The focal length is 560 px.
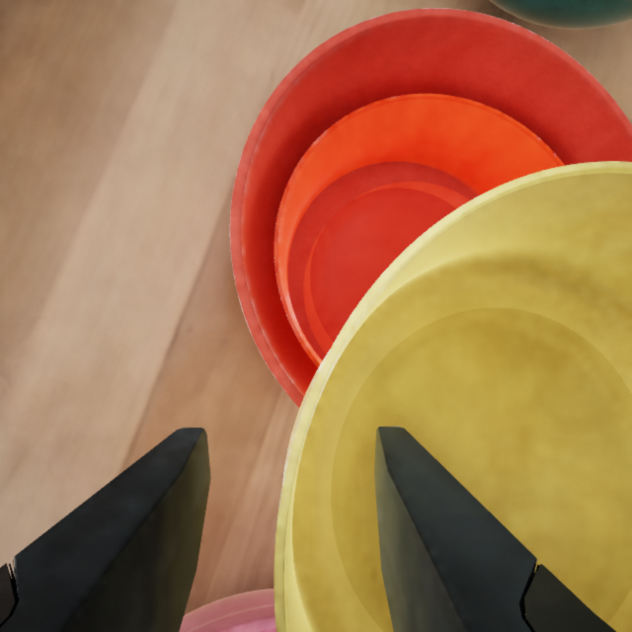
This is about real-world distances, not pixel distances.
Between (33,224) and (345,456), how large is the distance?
160 millimetres

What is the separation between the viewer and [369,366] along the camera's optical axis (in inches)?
4.71

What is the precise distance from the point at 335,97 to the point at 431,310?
4.21 inches

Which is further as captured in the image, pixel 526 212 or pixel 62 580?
pixel 526 212

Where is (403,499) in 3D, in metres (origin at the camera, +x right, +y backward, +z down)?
(0.010, -0.067, 0.022)

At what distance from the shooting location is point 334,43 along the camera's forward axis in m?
0.165

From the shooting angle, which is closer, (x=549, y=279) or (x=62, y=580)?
(x=62, y=580)

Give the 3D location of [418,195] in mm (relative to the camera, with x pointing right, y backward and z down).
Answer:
(43, -238, -51)

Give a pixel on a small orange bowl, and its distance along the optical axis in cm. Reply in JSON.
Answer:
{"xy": [448, 141], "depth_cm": 21.9}

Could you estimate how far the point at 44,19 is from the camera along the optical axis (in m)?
0.218

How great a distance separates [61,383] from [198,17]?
157mm

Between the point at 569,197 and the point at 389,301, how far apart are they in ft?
0.130

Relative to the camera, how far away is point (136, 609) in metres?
0.062

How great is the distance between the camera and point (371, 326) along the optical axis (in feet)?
0.388

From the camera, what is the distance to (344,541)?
4.54 inches

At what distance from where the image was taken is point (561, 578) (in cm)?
12.6

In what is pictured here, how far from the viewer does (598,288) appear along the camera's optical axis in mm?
129

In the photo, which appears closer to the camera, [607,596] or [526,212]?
[526,212]
